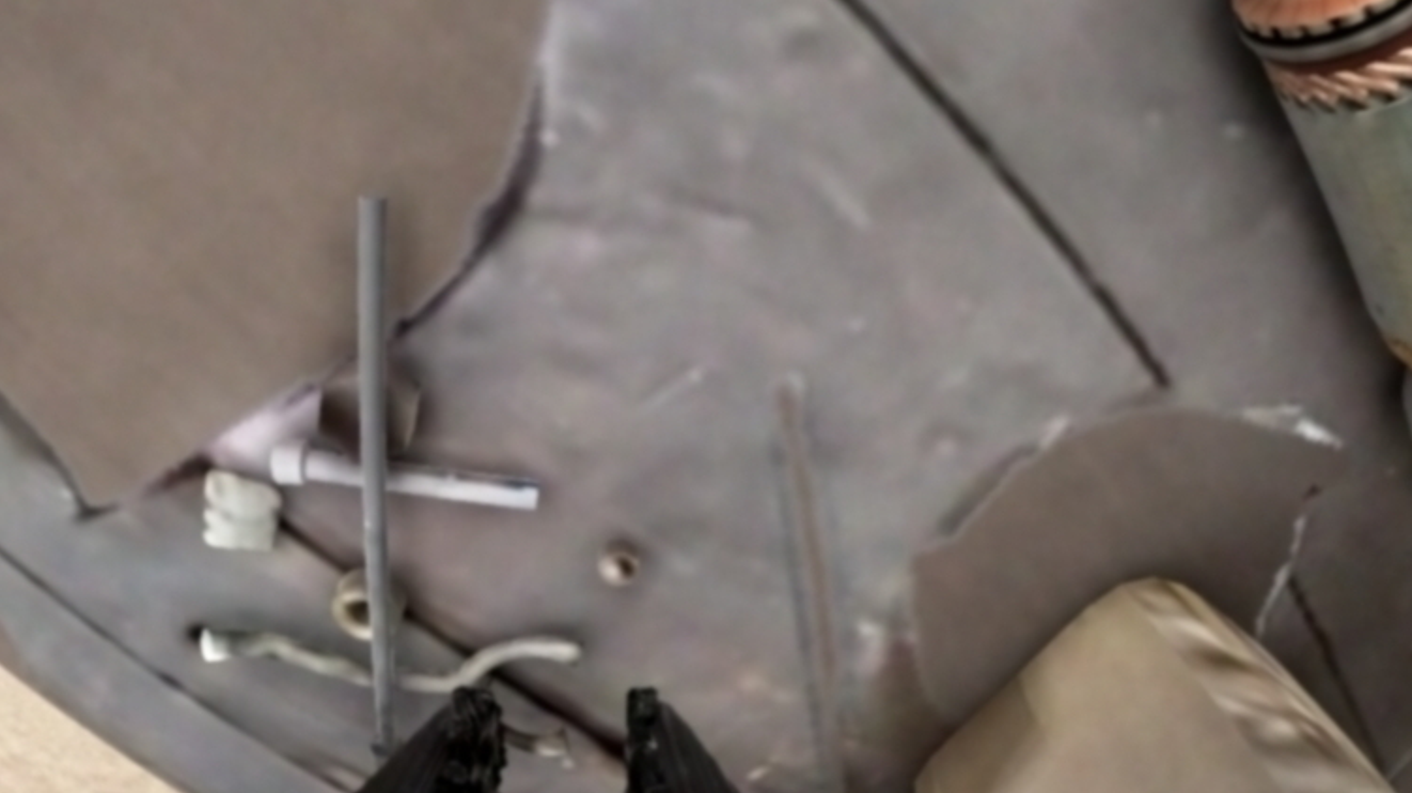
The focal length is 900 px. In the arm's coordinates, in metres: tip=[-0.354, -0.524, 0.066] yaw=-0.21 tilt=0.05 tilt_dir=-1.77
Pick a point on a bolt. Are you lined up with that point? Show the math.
Bolt: pixel (429, 480)
Going straight down, the gripper lands at: (578, 441)
Gap right in the image ≈ -0.026 m
Gap up in the image ≈ -0.007 m
Image right, in the arm's axes = (cos(yaw), sin(yaw)) = (cos(-0.21), sin(-0.21)) = (0.978, -0.208)
Image up, in the arm's axes = (-sin(yaw), cos(yaw)) = (0.208, 0.978)
Move = gap right × image right + gap up × image up = -0.026 × (0.978, -0.208) + (-0.007) × (0.208, 0.978) = (-0.027, -0.001) m
Target = tip + move = (-0.354, -0.524) + (-0.027, -0.001) = (-0.381, -0.525) m
Distance to move = √((-0.027)² + (-0.001)²) = 0.027 m
Lined up (within 0.02 m)? 0.027 ≥ 0.02, so no
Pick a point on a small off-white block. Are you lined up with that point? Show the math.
Small off-white block: pixel (247, 517)
Going straight down, the gripper lands at: (578, 441)
Gap right in the image ≈ -0.064 m
Gap up in the image ≈ -0.019 m
Image right, in the arm's axes = (cos(yaw), sin(yaw)) = (cos(-0.21), sin(-0.21)) = (0.978, -0.208)
Image up, in the arm's axes = (-sin(yaw), cos(yaw)) = (0.208, 0.978)
Move = gap right × image right + gap up × image up = -0.064 × (0.978, -0.208) + (-0.019) × (0.208, 0.978) = (-0.067, -0.005) m
Target = tip + move = (-0.354, -0.524) + (-0.067, -0.005) = (-0.421, -0.529) m
Distance to move = √((-0.067)² + (-0.005)²) = 0.067 m
Lined up (within 0.02 m)? 0.067 ≥ 0.02, so no
